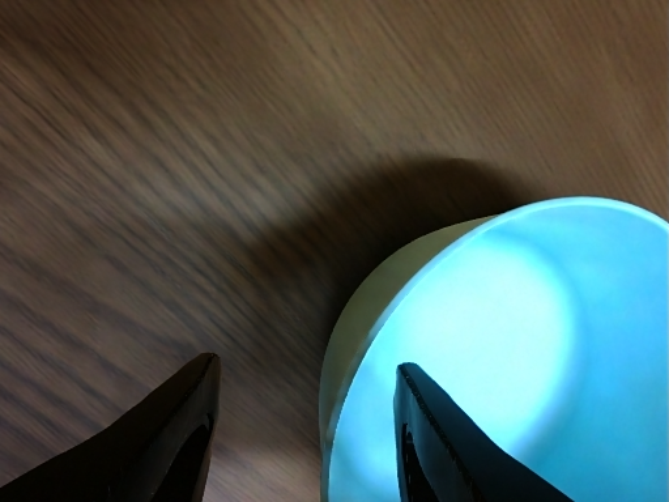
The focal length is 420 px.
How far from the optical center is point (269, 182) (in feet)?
0.394

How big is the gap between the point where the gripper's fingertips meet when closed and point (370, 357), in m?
0.039

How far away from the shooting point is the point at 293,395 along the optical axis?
0.132 meters

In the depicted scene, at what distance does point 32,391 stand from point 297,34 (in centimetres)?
12.1

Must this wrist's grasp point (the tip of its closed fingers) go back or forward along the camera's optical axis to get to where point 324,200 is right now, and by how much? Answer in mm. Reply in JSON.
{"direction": "forward", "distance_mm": 27}

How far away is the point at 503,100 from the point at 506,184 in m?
0.028

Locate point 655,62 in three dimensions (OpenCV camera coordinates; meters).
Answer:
(0.117, -0.069, 0.151)

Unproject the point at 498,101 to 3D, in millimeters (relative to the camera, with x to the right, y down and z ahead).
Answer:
(54, -49, 136)

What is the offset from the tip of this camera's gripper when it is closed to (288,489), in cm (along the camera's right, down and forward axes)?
(-0.9, 4.8, 3.7)

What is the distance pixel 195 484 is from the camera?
0.079 metres

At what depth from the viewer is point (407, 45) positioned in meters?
0.125

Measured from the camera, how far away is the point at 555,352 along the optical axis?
0.153 meters

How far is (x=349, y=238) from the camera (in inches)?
5.08

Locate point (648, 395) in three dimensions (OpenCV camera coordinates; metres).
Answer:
(0.100, 0.046, 0.132)

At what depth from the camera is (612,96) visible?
148mm

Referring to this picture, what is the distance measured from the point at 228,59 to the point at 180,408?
89 mm

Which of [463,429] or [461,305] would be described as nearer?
[463,429]

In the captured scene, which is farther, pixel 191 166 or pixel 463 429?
pixel 191 166

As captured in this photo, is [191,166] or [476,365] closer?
[191,166]

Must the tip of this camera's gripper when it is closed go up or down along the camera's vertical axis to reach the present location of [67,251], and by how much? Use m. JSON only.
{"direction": "up", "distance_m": 0.030}

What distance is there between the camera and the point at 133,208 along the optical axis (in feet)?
0.365

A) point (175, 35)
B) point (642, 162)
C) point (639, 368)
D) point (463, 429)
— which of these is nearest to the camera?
point (463, 429)

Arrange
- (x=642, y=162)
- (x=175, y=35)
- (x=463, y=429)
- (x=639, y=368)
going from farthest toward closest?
1. (x=642, y=162)
2. (x=639, y=368)
3. (x=175, y=35)
4. (x=463, y=429)

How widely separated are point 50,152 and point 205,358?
2.61 inches

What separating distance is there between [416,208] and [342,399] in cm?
7.2

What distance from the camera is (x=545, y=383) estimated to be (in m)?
0.154

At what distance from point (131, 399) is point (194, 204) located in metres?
0.058
